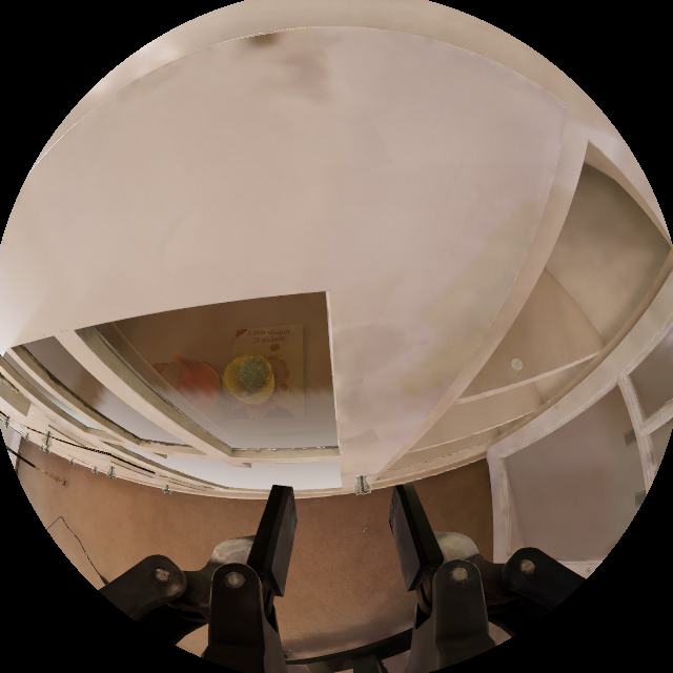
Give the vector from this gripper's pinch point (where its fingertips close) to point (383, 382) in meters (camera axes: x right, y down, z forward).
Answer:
(0.017, -0.045, 0.020)

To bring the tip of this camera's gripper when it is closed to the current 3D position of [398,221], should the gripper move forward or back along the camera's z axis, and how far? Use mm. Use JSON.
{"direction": "back", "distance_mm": 32}

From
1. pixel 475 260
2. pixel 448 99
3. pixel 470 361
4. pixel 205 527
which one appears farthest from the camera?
pixel 205 527

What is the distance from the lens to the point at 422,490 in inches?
28.48

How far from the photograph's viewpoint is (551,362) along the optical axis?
28.6 cm

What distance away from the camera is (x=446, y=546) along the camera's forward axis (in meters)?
0.045

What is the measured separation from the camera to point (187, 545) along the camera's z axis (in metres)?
0.553

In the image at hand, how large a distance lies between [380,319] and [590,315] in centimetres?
66.0

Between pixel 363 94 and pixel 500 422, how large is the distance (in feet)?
2.268

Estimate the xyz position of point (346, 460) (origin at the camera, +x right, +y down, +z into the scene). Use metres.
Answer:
(0.010, 0.125, 0.221)

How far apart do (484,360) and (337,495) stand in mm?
822

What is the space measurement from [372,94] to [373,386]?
9.7cm

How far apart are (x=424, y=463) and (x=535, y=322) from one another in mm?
607

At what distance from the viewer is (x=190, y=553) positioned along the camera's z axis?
53.1 cm

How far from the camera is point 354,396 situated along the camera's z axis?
106 mm

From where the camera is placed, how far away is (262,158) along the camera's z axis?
3.3cm

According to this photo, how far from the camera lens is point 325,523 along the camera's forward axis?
0.666m

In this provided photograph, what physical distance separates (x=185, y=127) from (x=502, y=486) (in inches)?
38.11

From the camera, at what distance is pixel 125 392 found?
9.4 cm

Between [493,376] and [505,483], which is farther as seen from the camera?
[505,483]

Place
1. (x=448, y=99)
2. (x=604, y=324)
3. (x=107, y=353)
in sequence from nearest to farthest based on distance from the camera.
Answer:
(x=448, y=99) < (x=107, y=353) < (x=604, y=324)

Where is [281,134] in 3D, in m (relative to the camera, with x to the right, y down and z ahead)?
(-0.010, -0.035, 0.030)

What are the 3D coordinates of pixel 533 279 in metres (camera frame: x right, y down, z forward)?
(0.095, -0.028, 0.086)

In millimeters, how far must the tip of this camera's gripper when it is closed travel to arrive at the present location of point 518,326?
419

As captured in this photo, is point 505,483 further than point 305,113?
Yes

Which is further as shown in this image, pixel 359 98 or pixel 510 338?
pixel 510 338

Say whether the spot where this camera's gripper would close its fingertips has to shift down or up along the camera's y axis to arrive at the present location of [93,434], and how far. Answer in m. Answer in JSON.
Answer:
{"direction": "down", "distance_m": 0.073}
